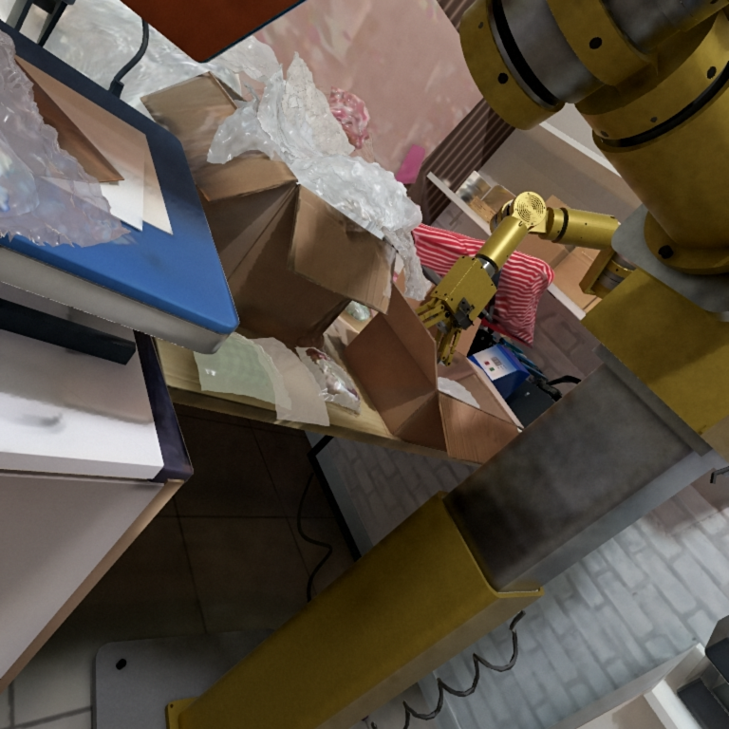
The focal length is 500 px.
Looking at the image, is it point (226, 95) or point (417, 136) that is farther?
point (417, 136)

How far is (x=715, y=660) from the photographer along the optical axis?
2.405 ft

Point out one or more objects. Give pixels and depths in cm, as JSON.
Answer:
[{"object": "translucent plastic bag", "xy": [292, 380], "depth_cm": 62.5}, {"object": "crumpled plastic wrap sheet", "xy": [299, 88], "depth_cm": 71.6}, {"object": "pale green translucent bag", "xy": [233, 363], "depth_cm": 55.1}, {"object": "blue flat heat press", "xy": [144, 297], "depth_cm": 30.9}]

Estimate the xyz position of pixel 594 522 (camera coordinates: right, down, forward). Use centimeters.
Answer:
(26.8, 18.4, 57.5)

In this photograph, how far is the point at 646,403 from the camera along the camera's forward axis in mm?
550

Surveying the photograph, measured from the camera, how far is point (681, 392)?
18.49 inches

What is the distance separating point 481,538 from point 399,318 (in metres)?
0.33

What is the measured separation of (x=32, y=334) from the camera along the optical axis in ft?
1.26

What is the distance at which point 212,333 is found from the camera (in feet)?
1.14

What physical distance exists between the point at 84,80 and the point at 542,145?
1.49 m

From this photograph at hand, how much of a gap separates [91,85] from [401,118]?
1135 millimetres

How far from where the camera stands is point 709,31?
11.33 inches

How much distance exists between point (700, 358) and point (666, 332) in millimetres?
40

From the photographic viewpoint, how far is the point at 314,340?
0.75m

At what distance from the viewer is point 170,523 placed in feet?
4.22

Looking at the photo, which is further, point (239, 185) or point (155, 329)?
point (239, 185)

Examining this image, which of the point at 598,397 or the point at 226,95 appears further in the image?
the point at 226,95

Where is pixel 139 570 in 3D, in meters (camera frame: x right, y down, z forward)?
(-0.518, 0.474, 1.137)
